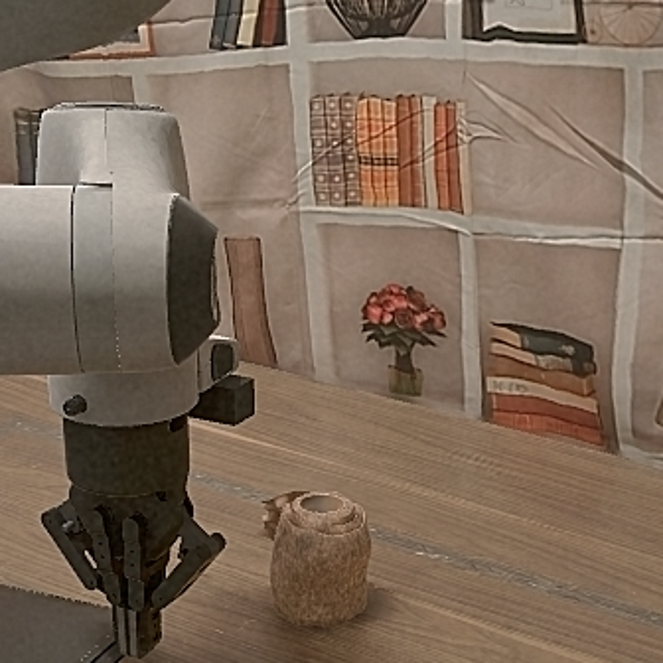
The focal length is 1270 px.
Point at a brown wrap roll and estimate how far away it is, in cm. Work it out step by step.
Position in the image: (334, 561)
Edge pixels: (313, 491), (313, 625)
Apparent size = 625 - 491 = 134 px
Real size: about 9.5 cm
Distance from the camera = focal length * real size / apparent size = 1270 * 9.5 / 134 = 90.0 cm
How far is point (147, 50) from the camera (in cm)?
135.6
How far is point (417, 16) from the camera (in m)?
1.188
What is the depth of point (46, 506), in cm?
106.3
